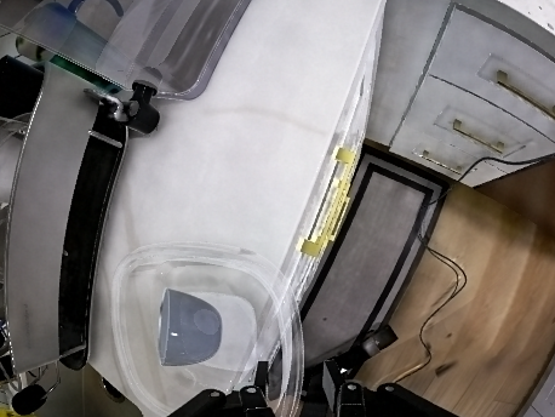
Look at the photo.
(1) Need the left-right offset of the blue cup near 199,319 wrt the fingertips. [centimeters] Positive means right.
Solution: -7.0
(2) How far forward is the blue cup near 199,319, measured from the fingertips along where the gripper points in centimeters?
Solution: 1.7
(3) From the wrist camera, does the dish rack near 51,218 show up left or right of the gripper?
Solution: left
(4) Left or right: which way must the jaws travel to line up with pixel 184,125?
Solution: left
